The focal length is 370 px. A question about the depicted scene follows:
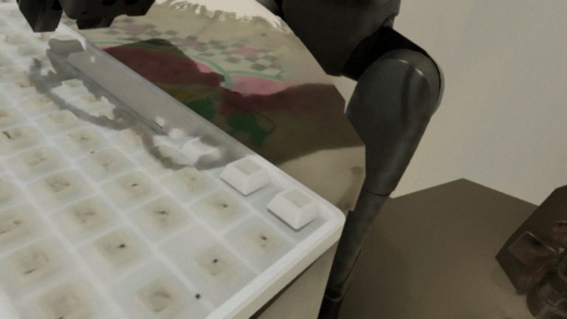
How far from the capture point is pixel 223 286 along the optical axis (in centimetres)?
11.5

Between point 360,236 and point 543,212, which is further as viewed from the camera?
point 543,212

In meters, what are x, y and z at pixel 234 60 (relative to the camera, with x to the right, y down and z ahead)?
(-0.036, -0.073, 0.270)

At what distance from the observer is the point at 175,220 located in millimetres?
133

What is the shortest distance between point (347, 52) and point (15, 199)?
39.6 cm

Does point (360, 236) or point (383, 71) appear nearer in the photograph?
point (383, 71)

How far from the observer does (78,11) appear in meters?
0.16

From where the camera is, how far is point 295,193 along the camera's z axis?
5.76 inches

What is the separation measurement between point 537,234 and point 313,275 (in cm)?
121.8

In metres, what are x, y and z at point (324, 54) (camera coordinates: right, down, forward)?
(0.052, -0.134, 0.468)

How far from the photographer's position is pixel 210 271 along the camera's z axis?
11.5cm

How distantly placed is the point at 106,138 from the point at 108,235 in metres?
0.06

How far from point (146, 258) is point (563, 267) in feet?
3.77

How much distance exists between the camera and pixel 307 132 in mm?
207

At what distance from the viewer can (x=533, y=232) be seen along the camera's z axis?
1091mm

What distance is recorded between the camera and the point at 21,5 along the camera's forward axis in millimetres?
178

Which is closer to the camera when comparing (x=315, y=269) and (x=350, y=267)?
(x=315, y=269)
